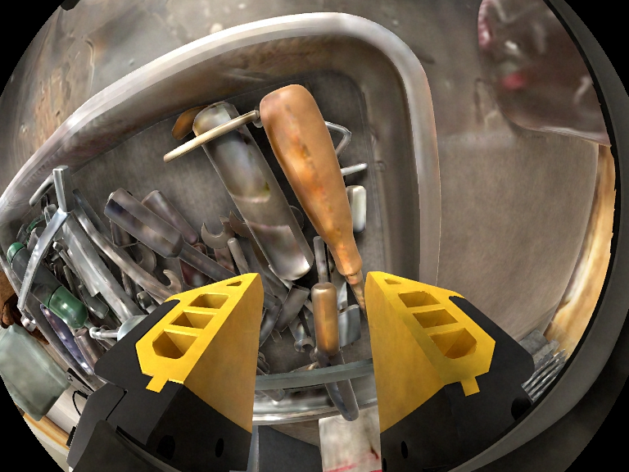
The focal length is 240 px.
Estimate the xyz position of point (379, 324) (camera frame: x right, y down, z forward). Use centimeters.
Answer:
(2.2, 3.0, 7.6)

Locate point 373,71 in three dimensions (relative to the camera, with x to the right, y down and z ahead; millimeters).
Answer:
(28, -78, 91)

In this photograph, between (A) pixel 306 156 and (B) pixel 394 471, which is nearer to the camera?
(B) pixel 394 471

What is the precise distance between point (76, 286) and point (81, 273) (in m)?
0.05

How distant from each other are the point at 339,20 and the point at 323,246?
0.397 feet

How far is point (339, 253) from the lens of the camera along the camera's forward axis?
126 mm

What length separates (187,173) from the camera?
0.12 m

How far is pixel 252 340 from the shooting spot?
80 millimetres

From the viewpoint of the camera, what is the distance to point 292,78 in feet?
0.35

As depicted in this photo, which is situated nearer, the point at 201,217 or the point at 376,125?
the point at 376,125

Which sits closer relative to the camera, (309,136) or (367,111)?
(309,136)

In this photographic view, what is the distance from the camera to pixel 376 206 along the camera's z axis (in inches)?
5.65

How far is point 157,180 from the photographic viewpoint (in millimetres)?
123

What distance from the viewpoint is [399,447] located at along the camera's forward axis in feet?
0.15

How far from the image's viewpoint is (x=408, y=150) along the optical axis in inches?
3.85

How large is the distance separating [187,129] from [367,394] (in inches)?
10.11

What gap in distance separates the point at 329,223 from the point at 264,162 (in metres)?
0.04
